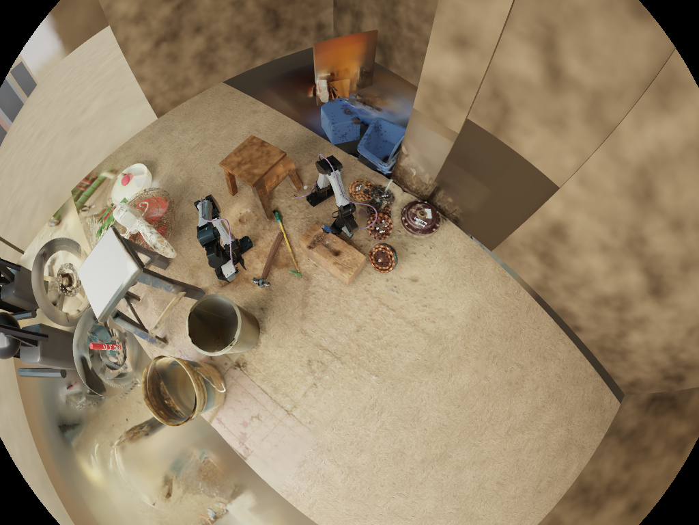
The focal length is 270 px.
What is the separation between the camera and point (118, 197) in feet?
5.254

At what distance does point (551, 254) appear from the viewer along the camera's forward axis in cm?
120.1

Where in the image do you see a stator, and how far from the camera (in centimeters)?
[383,264], 145.2 centimeters

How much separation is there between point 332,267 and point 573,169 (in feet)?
4.153

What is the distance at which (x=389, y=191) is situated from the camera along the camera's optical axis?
5.477 ft

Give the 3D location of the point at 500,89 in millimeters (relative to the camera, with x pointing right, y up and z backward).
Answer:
(627, 717, -831)

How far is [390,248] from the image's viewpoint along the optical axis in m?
1.396

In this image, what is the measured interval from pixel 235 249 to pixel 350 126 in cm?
113.4

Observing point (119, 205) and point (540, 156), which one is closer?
point (540, 156)

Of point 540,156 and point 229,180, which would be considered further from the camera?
point 229,180

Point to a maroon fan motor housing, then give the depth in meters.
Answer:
(414, 219), 1.533 meters

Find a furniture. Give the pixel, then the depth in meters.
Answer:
(112, 262), 0.884 meters

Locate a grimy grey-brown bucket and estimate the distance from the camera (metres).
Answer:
(209, 329), 1.233 metres

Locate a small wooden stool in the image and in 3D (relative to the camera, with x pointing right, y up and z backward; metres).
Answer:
[250, 159], at (-0.559, 0.578, -1.371)

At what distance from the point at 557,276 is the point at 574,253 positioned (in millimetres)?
234

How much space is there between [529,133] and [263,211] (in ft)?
4.734

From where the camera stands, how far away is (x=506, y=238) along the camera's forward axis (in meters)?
1.412

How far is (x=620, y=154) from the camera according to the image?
1.915 feet

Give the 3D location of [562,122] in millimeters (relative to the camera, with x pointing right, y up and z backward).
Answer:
(845, 557, -729)

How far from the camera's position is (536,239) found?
1.233 metres

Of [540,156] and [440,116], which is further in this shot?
[440,116]

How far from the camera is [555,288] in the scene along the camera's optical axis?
132.6cm
